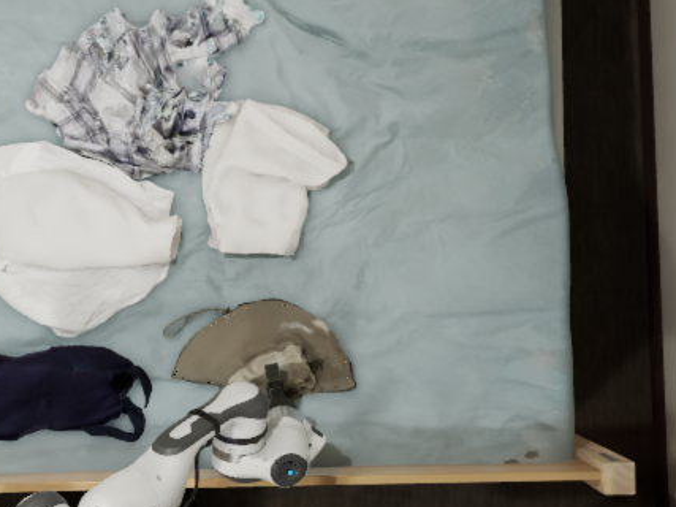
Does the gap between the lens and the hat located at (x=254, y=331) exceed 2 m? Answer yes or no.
yes

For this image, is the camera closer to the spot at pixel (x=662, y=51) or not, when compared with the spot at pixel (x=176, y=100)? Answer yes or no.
no

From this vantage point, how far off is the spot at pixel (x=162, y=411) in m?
2.96

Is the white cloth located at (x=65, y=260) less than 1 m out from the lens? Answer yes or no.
no

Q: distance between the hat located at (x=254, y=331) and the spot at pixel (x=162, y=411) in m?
0.25

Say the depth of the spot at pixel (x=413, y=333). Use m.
2.98

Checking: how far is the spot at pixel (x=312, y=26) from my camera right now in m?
3.00

